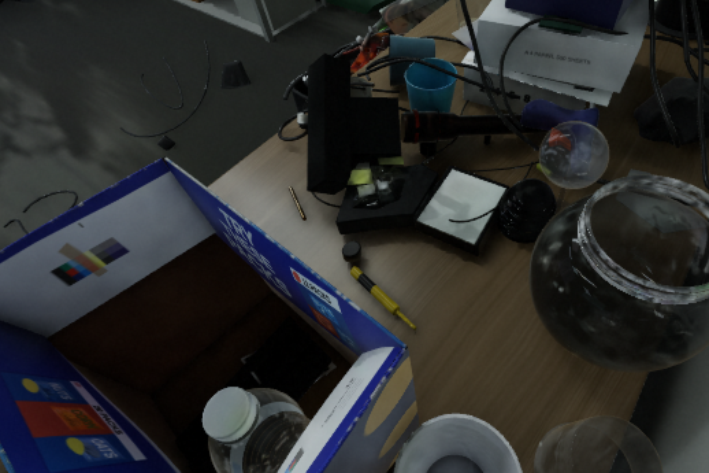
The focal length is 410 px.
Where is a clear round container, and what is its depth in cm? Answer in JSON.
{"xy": [638, 303], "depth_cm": 32.7}
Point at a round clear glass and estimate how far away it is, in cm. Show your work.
Position in the image: (565, 167)
Edges: (546, 134), (588, 184)
Span in pixels = √((588 - 546)² + (184 - 134)²) = 65 px
Real span ≈ 7.2 cm
Depth = focal length × real span / span in pixels = 410 × 7.2 / 65 = 45.4 cm
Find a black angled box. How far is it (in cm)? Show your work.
Position in the image: (379, 196)
Edges: (343, 197), (424, 201)
Span in pixels = √((424 - 343)² + (201 - 197)²) = 81 px
Real span ≈ 10.7 cm
Depth = focal length × real span / span in pixels = 410 × 10.7 / 81 = 54.2 cm
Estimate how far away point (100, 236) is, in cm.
30.2
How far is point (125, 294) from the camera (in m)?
0.352
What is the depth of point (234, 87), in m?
1.809
